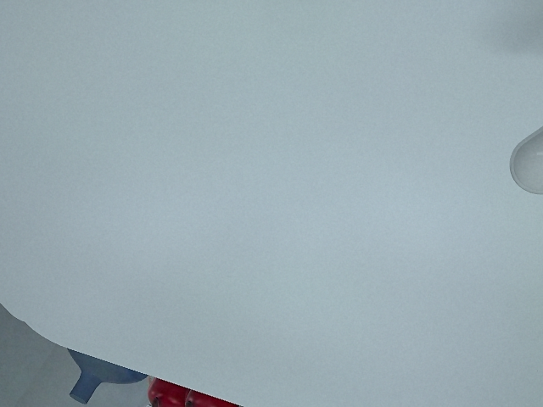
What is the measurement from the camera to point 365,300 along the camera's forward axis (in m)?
0.360

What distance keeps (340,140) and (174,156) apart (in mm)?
94

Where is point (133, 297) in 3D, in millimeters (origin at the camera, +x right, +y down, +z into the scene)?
(-98, 66, 491)

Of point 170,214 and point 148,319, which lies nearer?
point 170,214

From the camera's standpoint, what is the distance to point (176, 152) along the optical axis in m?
0.326

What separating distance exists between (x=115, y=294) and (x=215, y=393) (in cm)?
14.0

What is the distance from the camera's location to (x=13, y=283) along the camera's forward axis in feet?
1.898

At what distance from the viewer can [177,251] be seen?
40.6cm

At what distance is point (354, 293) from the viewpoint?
1.179 feet

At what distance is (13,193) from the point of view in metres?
0.439

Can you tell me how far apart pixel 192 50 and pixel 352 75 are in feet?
0.215

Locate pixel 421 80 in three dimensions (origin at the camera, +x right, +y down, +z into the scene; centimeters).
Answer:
(5.0, -4.2, 23.1)

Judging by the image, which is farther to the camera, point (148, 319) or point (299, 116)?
point (148, 319)

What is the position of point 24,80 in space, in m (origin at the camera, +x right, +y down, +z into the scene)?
(-0.118, -0.059, 0.332)

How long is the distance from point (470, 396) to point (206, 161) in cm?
20.8

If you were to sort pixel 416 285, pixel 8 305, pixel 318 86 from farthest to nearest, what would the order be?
pixel 8 305 → pixel 416 285 → pixel 318 86

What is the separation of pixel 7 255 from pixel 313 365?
252mm

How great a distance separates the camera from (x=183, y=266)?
419 millimetres

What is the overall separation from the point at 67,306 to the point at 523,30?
0.458 meters

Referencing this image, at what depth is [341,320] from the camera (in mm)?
388

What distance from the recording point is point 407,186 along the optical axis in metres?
0.276

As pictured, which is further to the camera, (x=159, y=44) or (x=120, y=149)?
(x=120, y=149)

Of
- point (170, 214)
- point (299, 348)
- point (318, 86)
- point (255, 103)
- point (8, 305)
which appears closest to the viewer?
point (318, 86)
